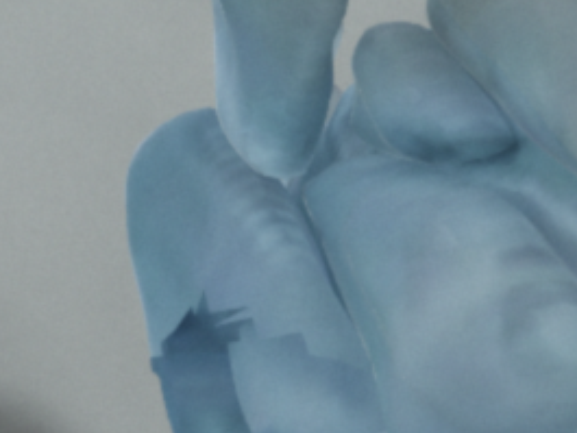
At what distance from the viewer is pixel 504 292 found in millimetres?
149

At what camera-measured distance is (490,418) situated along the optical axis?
14.6cm

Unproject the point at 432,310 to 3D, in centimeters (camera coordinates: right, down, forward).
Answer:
(1.7, 1.1, 15.1)

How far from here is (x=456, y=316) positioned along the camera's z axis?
149 mm

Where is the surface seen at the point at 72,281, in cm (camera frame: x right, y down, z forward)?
(-6.3, 1.9, 38.9)

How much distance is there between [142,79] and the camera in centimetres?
35.7

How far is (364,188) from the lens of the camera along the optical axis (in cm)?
17.0

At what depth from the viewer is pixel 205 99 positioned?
354 millimetres

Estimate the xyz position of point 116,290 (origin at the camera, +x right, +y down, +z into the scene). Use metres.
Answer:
(-0.050, 0.021, 0.386)

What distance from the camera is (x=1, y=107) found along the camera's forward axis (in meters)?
0.372

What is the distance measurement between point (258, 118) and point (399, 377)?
4.5 cm

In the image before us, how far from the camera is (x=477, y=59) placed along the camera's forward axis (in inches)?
6.49

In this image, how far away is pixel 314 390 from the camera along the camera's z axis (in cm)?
17.4
